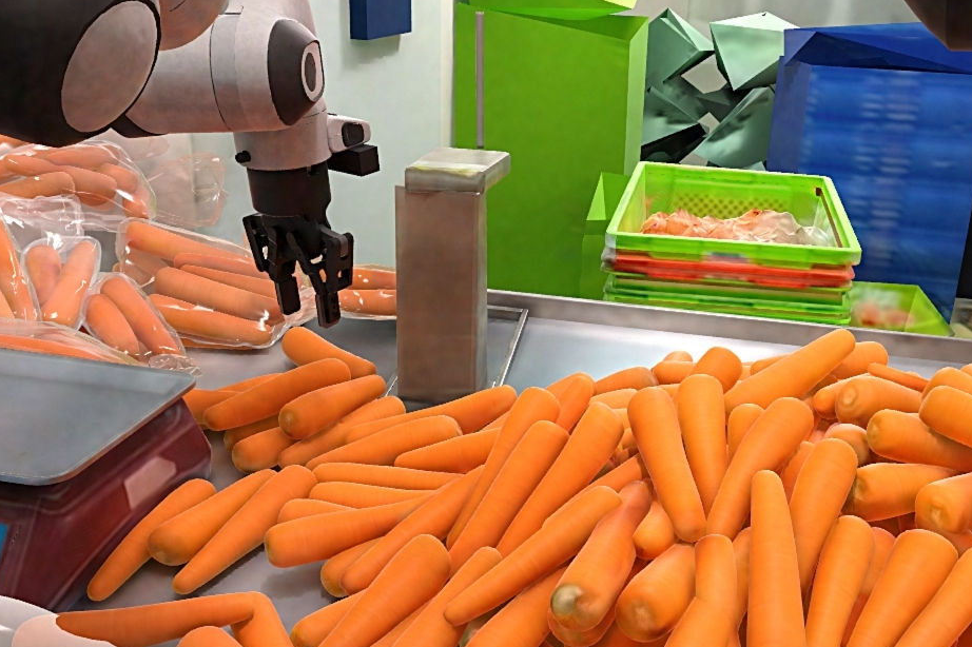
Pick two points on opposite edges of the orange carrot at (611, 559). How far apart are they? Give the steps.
Real size ≈ 4.0 cm
Opposite edges: (586, 542), (630, 572)
Apparent size = sqrt((630 - 586)^2 + (572 - 542)^2) = 53 px
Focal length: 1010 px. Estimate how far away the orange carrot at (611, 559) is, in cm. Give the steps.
Depth = focal length * real size / apparent size = 1010 * 4.0 / 53 = 76.2 cm
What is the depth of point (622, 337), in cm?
156.4
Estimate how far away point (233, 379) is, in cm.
133.2
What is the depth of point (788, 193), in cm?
214.4
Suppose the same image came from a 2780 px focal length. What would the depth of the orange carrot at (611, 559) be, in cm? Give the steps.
Depth = focal length * real size / apparent size = 2780 * 4.0 / 53 = 209.8 cm
